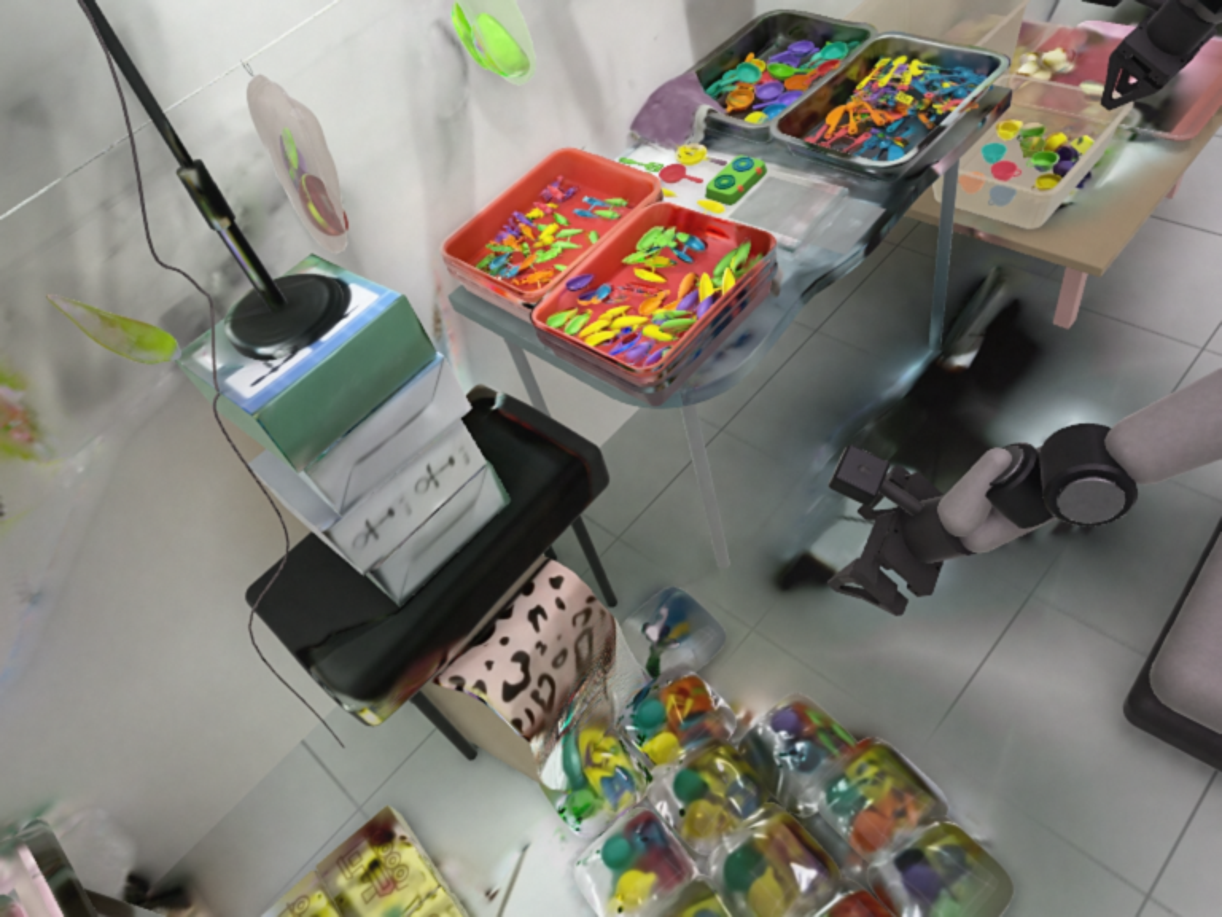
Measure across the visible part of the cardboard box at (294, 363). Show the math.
Physical span ≈ 21.0 cm
Edge pixels: (230, 420), (385, 286)
Apparent span = √((385 - 230)² + (420 - 286)²) = 205 px
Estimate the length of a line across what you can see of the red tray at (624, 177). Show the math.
Physical span ≈ 27.7 cm
Edge pixels: (474, 294), (616, 162)
Apparent span = √((616 - 474)² + (294 - 162)²) = 194 px
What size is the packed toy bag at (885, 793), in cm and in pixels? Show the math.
Physical span ≈ 13.6 cm
Edge pixels: (843, 837), (914, 765)
Apparent span = √((914 - 843)² + (837 - 765)²) = 101 px
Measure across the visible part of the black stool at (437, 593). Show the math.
Physical span ≈ 44.0 cm
Edge pixels: (337, 703), (582, 436)
Apparent span = √((582 - 337)² + (703 - 436)²) = 362 px
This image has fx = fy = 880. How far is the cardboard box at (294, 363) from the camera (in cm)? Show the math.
Distance = focal length · physical span / apparent span = 880 · 21.0 / 205 = 90.1 cm
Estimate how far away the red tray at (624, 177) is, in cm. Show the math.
Distance = focal length · physical span / apparent span = 880 · 27.7 / 194 = 125.6 cm
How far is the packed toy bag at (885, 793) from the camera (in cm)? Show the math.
Distance = focal length · physical span / apparent span = 880 · 13.6 / 101 = 118.5 cm
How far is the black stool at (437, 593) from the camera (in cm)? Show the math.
Distance = focal length · physical span / apparent span = 880 · 44.0 / 362 = 107.0 cm
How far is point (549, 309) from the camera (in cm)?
108.7
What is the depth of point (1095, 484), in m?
0.655
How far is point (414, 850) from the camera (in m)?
1.244
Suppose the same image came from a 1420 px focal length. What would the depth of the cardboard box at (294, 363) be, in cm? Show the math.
Distance = focal length · physical span / apparent span = 1420 · 21.0 / 205 = 145.5 cm
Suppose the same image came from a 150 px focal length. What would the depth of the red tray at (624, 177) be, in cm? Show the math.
Distance = focal length · physical span / apparent span = 150 · 27.7 / 194 = 21.4 cm
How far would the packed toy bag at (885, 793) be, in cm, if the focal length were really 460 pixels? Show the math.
Distance = focal length · physical span / apparent span = 460 · 13.6 / 101 = 61.9 cm
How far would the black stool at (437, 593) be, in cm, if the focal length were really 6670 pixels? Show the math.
Distance = focal length · physical span / apparent span = 6670 · 44.0 / 362 = 810.7 cm
